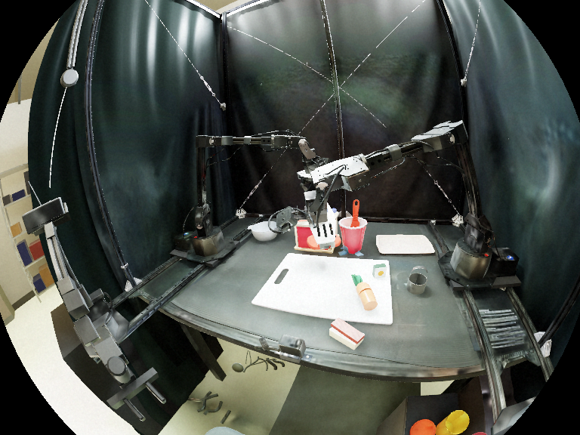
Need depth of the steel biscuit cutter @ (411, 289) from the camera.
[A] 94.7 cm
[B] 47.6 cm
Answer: B
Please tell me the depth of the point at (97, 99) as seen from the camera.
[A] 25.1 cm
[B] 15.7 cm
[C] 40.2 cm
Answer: C
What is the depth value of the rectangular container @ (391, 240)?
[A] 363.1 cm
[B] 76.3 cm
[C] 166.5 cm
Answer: B
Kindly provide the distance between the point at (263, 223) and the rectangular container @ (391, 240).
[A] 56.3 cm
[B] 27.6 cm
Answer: A
